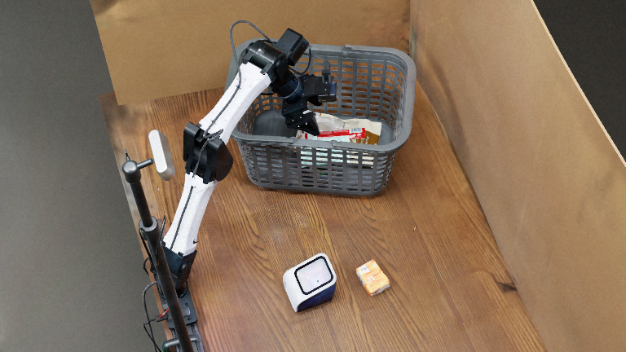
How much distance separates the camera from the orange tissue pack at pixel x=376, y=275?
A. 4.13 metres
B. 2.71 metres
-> B. 2.71 metres
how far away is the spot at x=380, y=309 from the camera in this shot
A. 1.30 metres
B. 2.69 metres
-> B. 2.69 metres
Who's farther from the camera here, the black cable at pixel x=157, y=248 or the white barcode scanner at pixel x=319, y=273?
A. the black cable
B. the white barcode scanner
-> B. the white barcode scanner
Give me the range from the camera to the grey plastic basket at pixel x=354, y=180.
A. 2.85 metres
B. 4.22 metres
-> A. 2.85 metres
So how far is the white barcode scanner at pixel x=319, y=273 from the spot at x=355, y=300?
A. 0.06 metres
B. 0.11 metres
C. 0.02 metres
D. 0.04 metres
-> B. 0.11 metres
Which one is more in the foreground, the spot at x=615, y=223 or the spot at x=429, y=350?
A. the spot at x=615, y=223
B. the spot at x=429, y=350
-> A. the spot at x=615, y=223
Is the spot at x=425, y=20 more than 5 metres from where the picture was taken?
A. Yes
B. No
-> B. No
